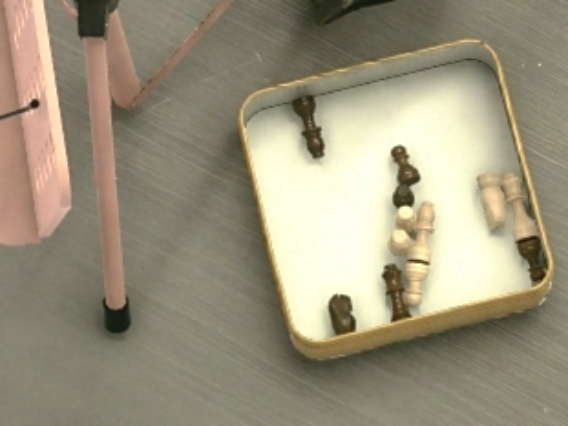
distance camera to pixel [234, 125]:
9.8 ft.
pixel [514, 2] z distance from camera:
9.9 ft.
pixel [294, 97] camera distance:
9.8 ft.
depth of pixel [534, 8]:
9.8 ft.
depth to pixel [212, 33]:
9.9 ft.
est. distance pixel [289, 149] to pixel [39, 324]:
0.7 ft.
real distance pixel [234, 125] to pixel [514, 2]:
0.7 ft.
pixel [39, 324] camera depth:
9.7 ft.
